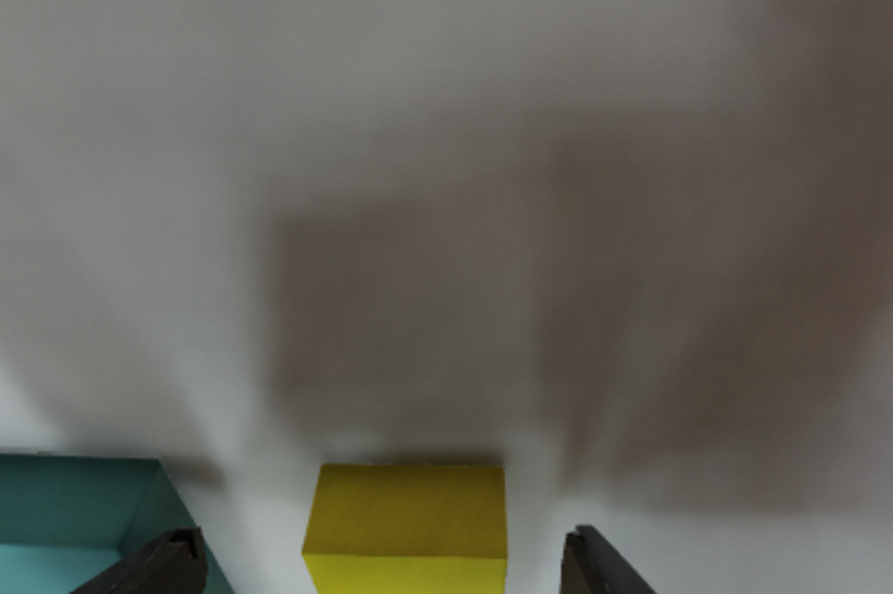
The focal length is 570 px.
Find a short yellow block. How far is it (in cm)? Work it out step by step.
Location: (400, 560)
Opposite edges: (308, 571), (506, 575)
Apparent size = sqrt((506 - 308)^2 + (575 - 571)^2) = 198 px
True size ≈ 2.9 cm
Distance = focal length * true size / apparent size = 570 * 2.9 / 198 = 8.3 cm
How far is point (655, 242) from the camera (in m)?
0.061
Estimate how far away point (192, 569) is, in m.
0.082
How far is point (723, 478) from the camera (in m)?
0.091
